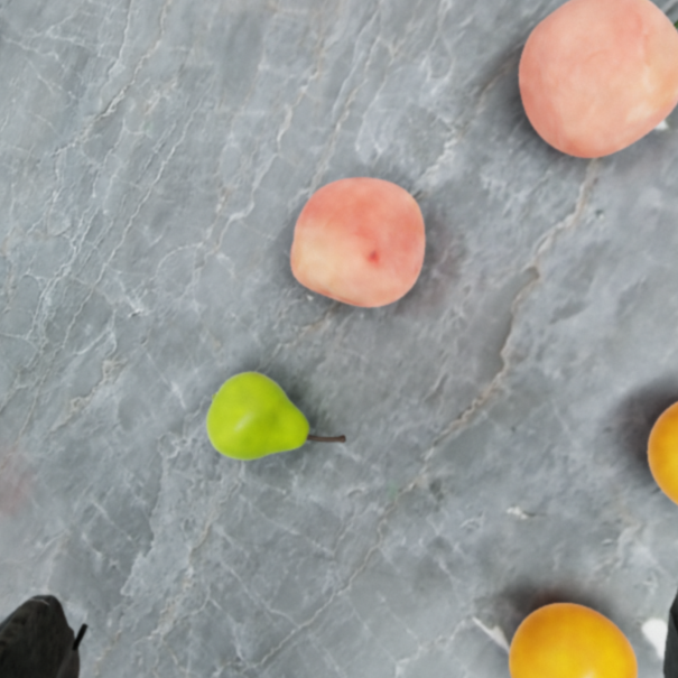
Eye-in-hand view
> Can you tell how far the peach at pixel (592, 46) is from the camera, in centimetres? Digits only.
17.5
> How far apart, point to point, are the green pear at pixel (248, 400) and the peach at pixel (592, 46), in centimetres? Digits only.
14.4
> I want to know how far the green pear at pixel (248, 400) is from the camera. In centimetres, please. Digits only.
23.1
